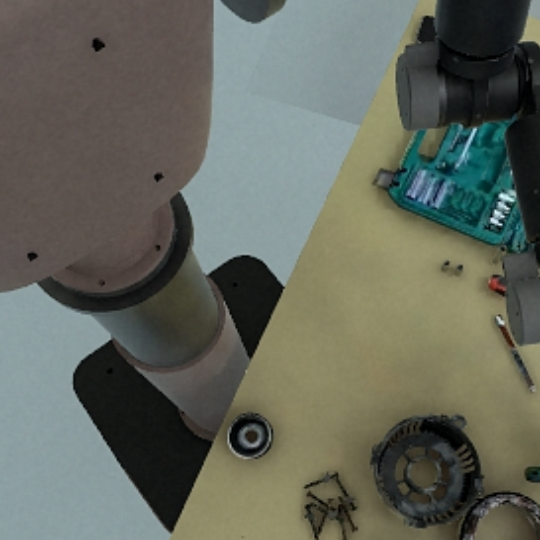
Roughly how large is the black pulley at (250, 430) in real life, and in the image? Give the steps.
Actual span: about 6.1 cm
Edge pixels: (250, 413), (250, 458)
Span in the image = 458 - 413 = 45 px
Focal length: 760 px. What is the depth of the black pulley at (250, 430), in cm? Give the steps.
Depth = focal length * actual span / span in the image = 760 * 6.1 / 45 = 103.0 cm
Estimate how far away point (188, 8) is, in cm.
43.8
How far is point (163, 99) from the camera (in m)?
0.48
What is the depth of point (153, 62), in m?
0.44
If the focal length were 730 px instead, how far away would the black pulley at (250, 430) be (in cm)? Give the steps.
Depth = focal length * actual span / span in the image = 730 * 6.1 / 45 = 99.0 cm
